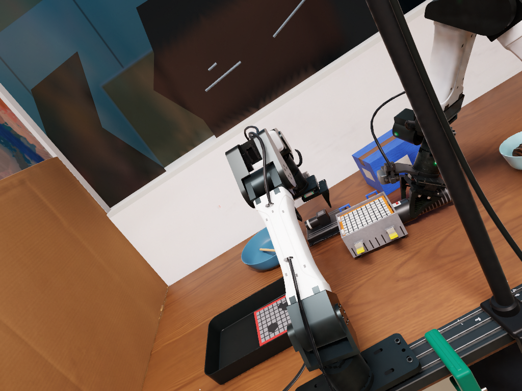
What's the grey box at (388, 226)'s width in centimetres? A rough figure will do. Approximately 14 centimeters.
